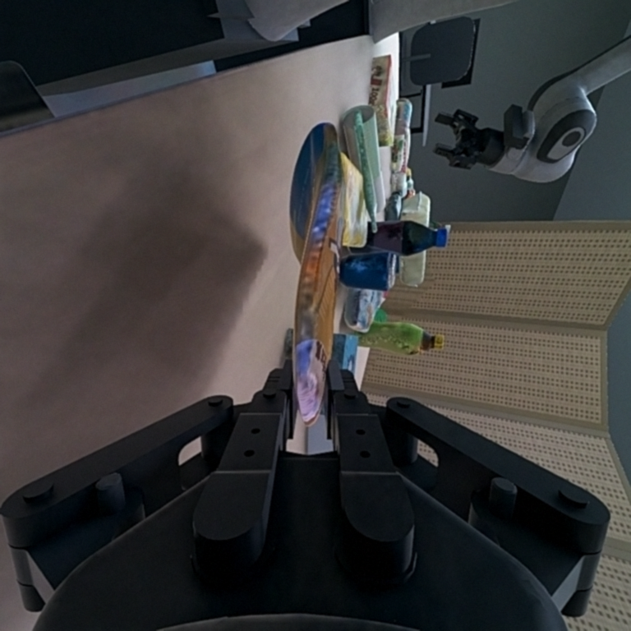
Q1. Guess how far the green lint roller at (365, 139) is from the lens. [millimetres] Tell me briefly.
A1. 445 mm or so.

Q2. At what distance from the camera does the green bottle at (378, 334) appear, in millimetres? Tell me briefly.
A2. 639 mm.

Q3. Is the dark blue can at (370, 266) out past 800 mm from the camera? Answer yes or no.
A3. No.

